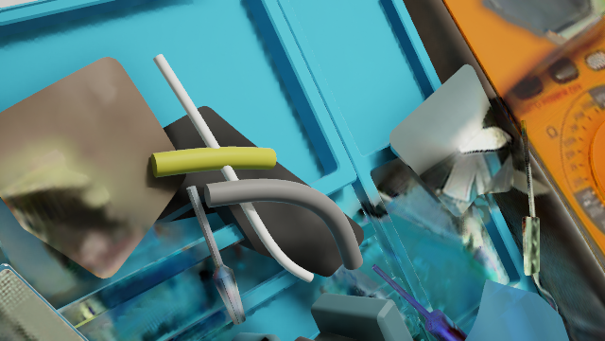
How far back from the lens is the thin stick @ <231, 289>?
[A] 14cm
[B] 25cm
[A]
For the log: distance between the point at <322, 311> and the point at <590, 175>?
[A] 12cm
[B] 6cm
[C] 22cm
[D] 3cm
[A]
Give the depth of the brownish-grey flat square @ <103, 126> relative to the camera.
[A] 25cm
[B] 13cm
[B]
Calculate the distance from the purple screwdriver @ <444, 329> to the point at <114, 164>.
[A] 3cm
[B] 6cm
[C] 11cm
[C]
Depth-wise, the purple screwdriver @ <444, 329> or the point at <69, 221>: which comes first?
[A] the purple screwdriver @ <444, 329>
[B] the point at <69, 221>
[B]
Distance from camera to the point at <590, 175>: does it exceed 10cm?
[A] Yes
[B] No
[A]
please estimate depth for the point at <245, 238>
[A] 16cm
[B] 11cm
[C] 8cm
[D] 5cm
[A]
